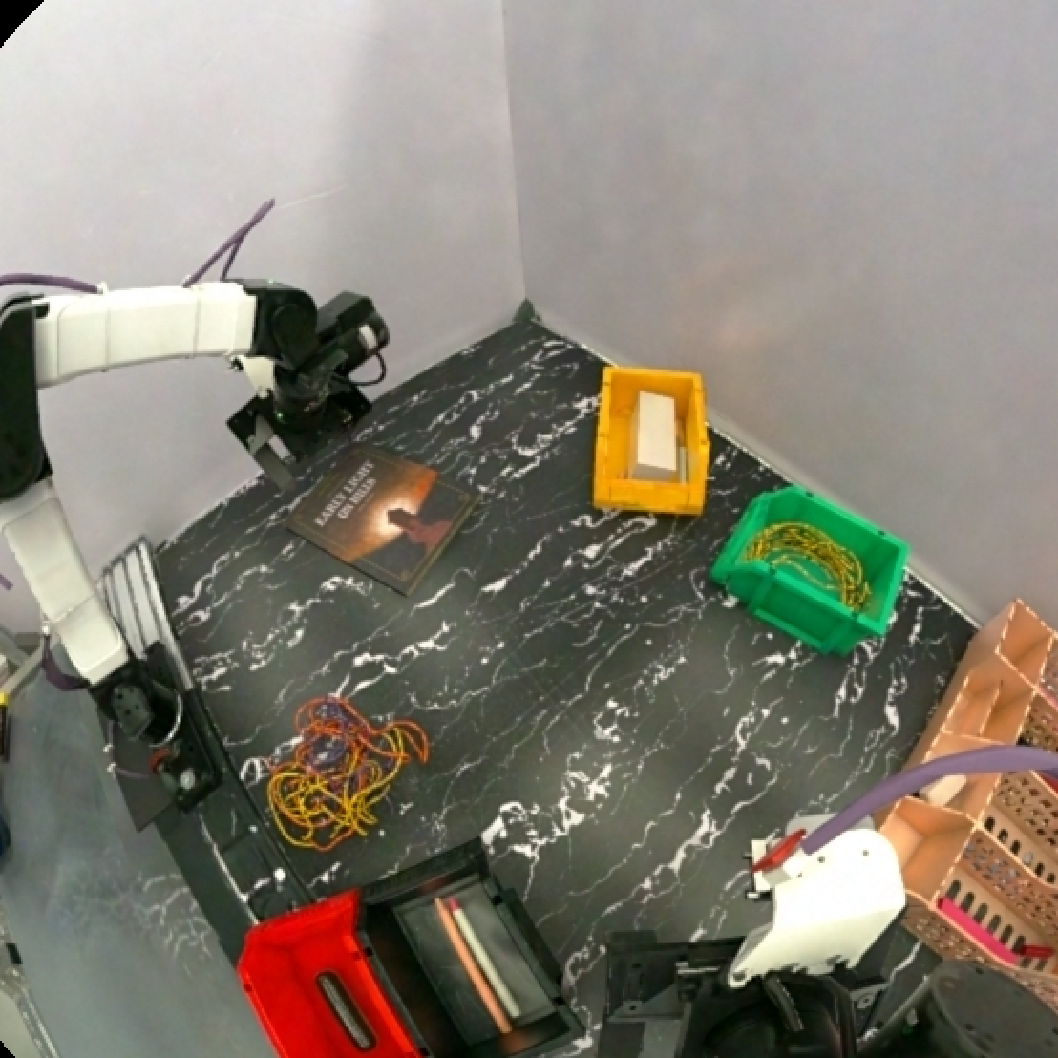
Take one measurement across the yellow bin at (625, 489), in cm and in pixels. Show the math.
True size ≈ 12.4 cm
Edge pixels: (597, 436), (710, 444)
Size in the image = √((710 - 597)² + (444 - 436)²) = 113 px
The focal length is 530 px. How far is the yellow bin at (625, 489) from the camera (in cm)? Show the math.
Distance from the camera = focal length · true size / size in the image = 530 · 12.4 / 113 = 58.2 cm
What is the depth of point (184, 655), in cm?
49.4
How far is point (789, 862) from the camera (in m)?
0.14
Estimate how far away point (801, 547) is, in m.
0.58
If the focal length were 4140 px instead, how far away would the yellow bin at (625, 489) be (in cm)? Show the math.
Distance from the camera = focal length · true size / size in the image = 4140 · 12.4 / 113 = 454.3 cm
